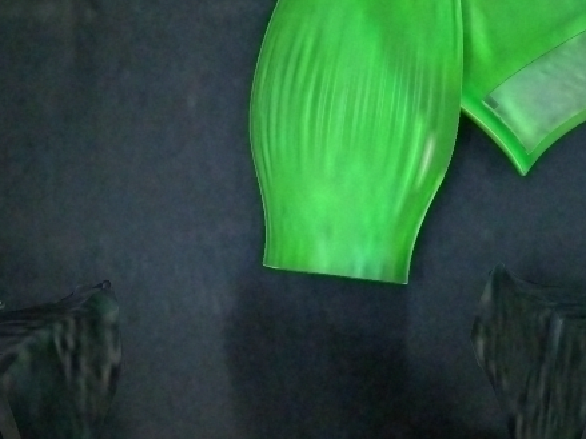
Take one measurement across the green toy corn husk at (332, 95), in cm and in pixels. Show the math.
Physical span: about 3.4 cm
Edge pixels: (252, 85), (460, 111)
Apparent span = sqrt((460 - 252)^2 + (111 - 85)^2) = 210 px
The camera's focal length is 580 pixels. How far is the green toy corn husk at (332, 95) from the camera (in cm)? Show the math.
Distance from the camera = focal length * physical span / apparent span = 580 * 3.4 / 210 = 9.4 cm
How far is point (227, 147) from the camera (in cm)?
10.3
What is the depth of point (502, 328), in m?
0.071
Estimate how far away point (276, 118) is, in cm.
9.4
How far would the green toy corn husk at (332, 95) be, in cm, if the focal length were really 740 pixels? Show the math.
Distance from the camera = focal length * physical span / apparent span = 740 * 3.4 / 210 = 12.0 cm
